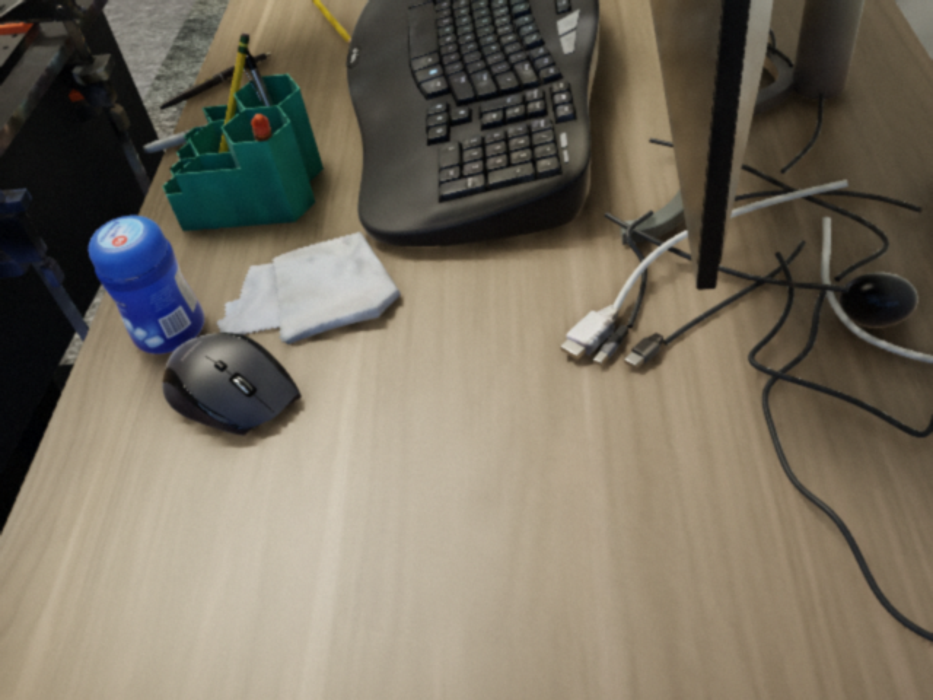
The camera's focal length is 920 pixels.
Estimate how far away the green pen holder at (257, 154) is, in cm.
81.8
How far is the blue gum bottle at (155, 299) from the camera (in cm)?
68.1
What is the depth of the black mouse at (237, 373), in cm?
66.4
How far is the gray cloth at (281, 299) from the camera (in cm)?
73.8
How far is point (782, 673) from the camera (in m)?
0.49
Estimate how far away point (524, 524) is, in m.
0.57
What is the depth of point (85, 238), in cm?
110.7
